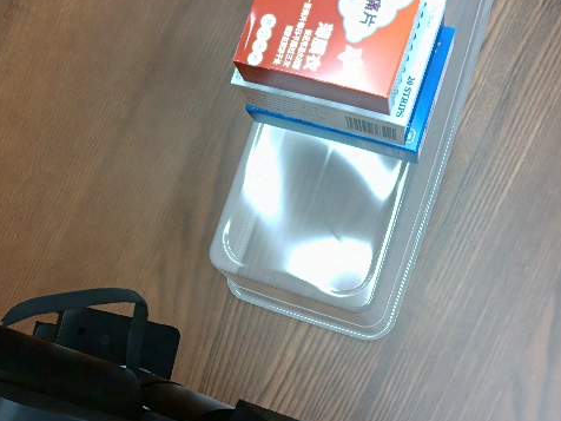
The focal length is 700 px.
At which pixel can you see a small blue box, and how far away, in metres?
(407, 150), 0.425 metres

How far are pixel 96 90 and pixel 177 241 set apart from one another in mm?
159

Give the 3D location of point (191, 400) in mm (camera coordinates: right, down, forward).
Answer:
(-35, 74, 270)

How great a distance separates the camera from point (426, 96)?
42.8cm

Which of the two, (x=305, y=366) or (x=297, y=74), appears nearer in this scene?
(x=297, y=74)

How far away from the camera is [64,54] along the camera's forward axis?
0.63 m

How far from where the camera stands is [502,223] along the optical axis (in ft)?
1.73

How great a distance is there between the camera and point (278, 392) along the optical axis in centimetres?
53.0

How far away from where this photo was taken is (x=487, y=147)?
1.772 feet

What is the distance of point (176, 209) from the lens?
1.893 ft

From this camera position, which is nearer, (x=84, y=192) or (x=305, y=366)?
(x=305, y=366)

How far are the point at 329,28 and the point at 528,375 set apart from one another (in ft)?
0.94

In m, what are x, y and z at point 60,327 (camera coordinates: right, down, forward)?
(-0.104, 0.055, 0.328)

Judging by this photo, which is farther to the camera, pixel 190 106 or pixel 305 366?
pixel 190 106

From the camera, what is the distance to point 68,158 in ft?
1.99

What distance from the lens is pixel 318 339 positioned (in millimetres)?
533

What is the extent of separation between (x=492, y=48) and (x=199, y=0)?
250 mm

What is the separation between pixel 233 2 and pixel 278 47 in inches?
9.66
